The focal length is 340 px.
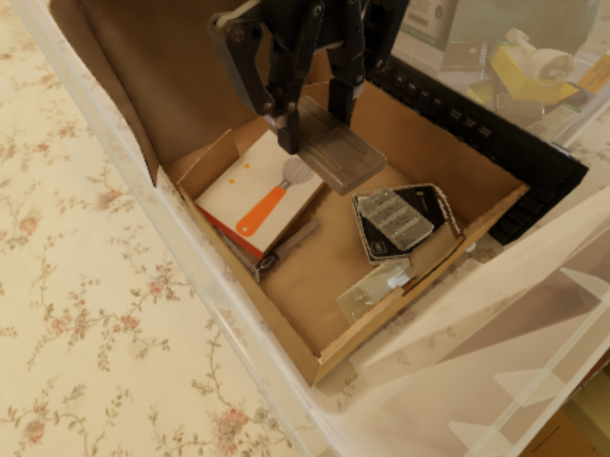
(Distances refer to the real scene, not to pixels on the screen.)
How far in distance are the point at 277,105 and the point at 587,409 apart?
436 mm

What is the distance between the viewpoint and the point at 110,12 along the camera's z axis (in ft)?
1.157

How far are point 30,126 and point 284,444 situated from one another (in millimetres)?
616

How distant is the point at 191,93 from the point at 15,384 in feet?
1.391

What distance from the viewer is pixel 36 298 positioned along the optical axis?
388 millimetres

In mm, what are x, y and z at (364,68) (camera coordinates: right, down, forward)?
(41, -118, 253)

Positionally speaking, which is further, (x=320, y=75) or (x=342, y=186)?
(x=320, y=75)

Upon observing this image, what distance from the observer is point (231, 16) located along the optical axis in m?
0.180

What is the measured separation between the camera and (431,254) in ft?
1.051

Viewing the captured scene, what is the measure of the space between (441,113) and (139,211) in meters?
0.423

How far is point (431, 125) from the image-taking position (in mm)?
432

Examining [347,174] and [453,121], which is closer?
[347,174]

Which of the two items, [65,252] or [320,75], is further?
[320,75]

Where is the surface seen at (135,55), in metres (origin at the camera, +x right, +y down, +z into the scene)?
(-0.211, -0.214, 0.386)

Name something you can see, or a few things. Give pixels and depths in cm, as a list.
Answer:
- razor [271,261]: 41.7 cm
- flat grey case [332,159]: 25.4 cm
- long black keyboard [554,166]: 37.0 cm

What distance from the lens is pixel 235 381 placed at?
356 mm

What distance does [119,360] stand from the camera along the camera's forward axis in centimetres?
35.3

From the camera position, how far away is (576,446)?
103.6 cm
